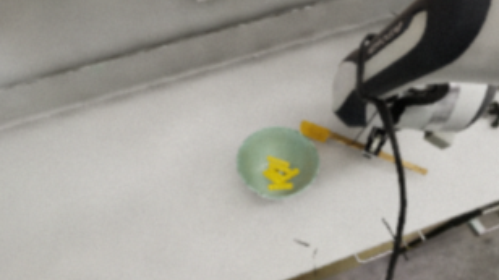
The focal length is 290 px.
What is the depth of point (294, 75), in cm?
79.9
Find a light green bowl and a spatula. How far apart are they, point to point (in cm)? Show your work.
Light green bowl: pixel (258, 144), depth ~ 63.5 cm
Spatula: pixel (319, 131), depth ~ 67.3 cm
Difference across the image ~ 15.0 cm
Depth difference = 67.3 - 63.5 = 3.8 cm
Total distance = sqrt(difference across the image**2 + depth difference**2) = sqrt(15.0**2 + 3.8**2) = 15.5 cm
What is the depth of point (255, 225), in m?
0.606
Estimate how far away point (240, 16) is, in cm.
75.0
